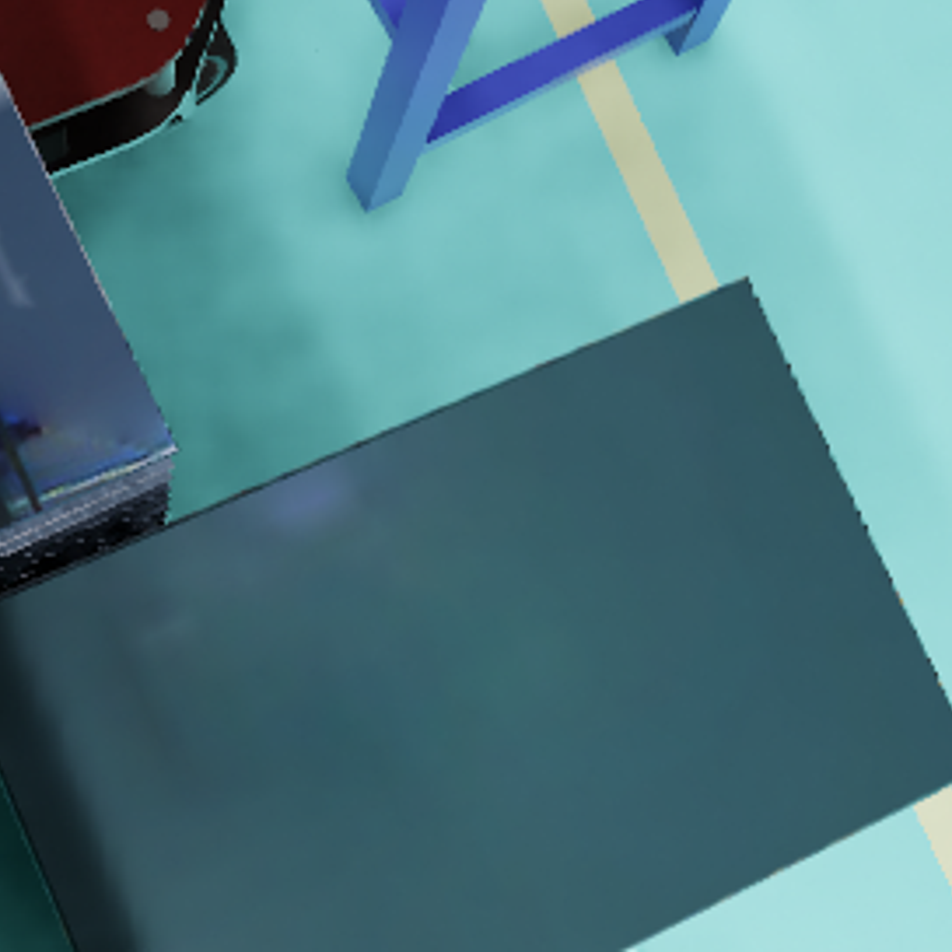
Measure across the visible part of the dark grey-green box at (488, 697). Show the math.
Physical size ≈ 45.3 cm
Edges: (46, 887), (871, 533)
Size in pixels = √((871 − 46)² + (887 − 533)²) = 898 px
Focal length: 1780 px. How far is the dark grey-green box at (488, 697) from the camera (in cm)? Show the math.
Distance from the camera = focal length × physical size / size in pixels = 1780 × 45.3 / 898 = 89.8 cm
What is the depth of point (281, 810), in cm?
86.6
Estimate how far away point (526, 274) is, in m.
1.35
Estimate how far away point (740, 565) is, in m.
0.92
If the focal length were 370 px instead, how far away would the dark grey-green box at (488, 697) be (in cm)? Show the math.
Distance from the camera = focal length × physical size / size in pixels = 370 × 45.3 / 898 = 18.7 cm
